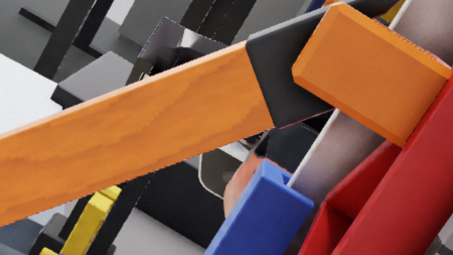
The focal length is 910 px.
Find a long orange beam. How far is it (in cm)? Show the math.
Location: (187, 119)
Edges: (104, 94), (135, 177)
Apparent size = √((135 − 104)² + (177 − 94)²) = 89 px
Real size ≈ 1.3 cm
Distance = focal length × real size ÷ apparent size = 910 × 1.3 ÷ 89 = 13.3 cm
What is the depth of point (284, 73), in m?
0.124
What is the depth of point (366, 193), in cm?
14.3
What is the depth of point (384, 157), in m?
0.133
